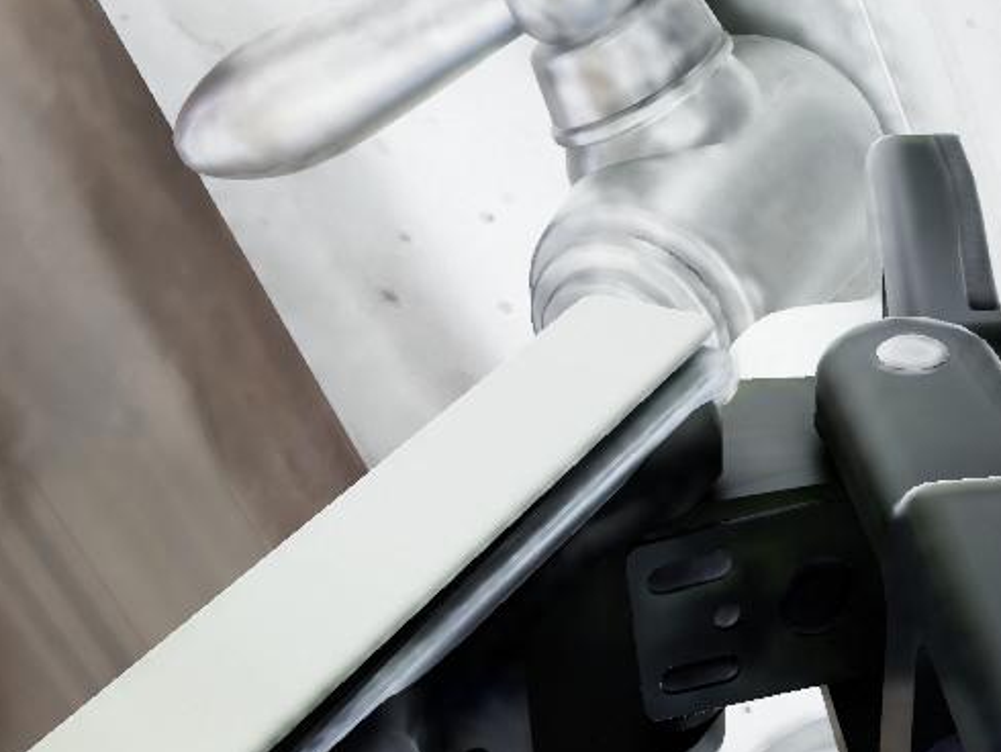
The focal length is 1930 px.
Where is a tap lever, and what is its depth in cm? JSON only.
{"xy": [278, 113], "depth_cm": 28.1}
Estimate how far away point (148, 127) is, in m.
0.383
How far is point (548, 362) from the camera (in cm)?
11.6
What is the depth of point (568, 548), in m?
0.109
